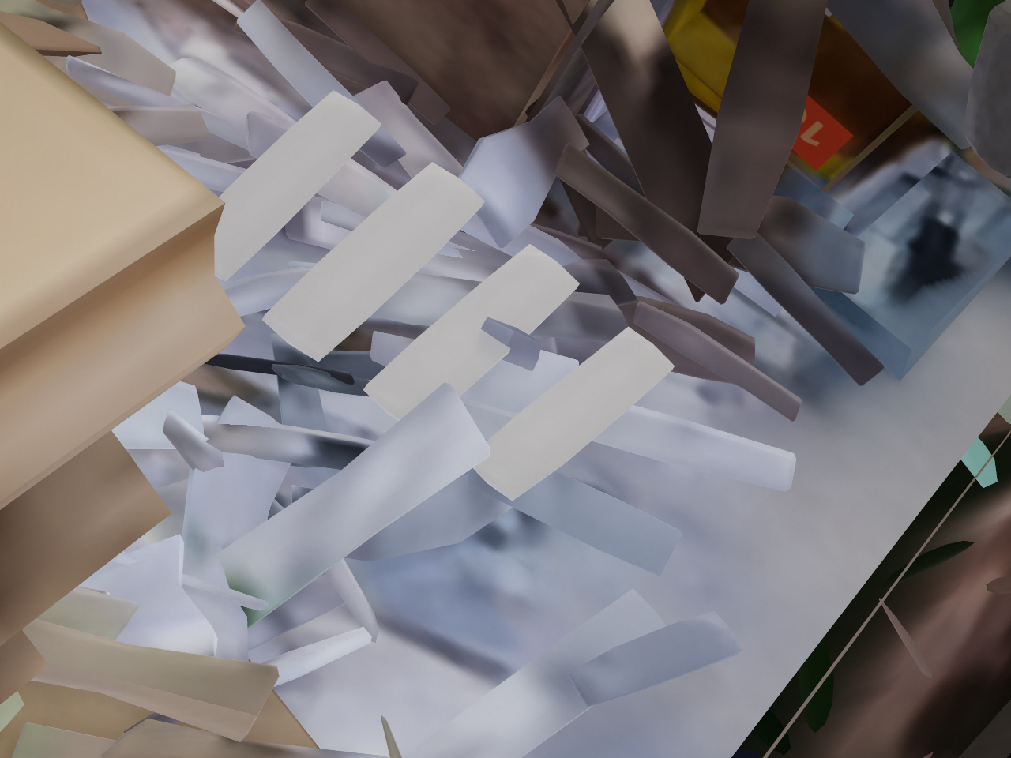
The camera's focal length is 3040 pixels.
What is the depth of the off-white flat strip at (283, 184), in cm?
73.7
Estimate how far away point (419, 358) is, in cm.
70.8
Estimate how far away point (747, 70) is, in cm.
74.2
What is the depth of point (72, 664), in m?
0.60
